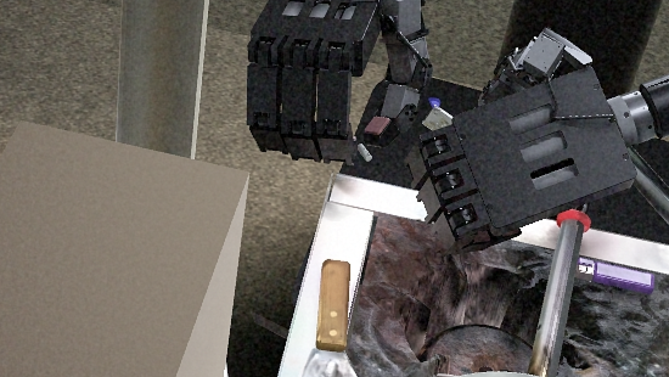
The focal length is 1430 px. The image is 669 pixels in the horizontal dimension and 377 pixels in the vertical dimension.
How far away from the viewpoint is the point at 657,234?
2.07 meters

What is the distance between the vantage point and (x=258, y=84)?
1.31 meters

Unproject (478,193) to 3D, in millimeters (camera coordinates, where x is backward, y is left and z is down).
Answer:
(-1218, -123, 5)

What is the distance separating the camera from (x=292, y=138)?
1331 mm

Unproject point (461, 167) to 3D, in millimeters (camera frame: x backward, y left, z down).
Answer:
(-1224, -109, -18)

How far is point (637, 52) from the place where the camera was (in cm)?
168.9

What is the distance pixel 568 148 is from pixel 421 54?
9.14 inches

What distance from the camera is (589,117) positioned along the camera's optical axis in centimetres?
121.5

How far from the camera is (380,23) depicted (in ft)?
4.63

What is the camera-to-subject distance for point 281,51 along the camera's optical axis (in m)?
1.31

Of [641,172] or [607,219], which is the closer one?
[641,172]

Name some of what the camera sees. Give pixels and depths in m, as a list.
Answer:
- purple lighter (635, 280): 1.440 m

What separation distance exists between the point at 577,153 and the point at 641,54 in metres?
0.53

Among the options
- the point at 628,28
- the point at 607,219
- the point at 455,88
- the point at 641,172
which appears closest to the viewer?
the point at 641,172

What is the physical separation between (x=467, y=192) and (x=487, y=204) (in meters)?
0.02

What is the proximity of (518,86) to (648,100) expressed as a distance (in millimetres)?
138

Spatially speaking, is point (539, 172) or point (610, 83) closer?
point (539, 172)

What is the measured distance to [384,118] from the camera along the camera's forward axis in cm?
139.0
